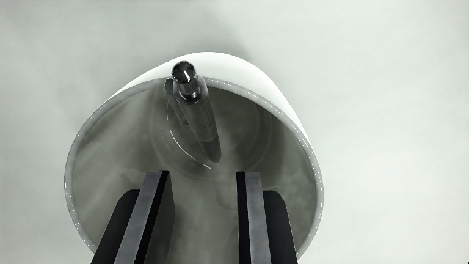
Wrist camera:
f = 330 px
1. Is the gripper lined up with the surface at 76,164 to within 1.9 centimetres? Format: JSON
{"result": false}
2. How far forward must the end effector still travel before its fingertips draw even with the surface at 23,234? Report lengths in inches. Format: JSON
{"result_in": 3.3}
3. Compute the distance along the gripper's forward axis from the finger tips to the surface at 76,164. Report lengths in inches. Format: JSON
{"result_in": 0.3}
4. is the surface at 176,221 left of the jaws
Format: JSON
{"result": true}
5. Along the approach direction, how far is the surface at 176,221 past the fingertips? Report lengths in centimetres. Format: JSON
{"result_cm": 3.4}
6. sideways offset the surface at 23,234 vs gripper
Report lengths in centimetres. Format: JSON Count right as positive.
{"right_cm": -14.8}
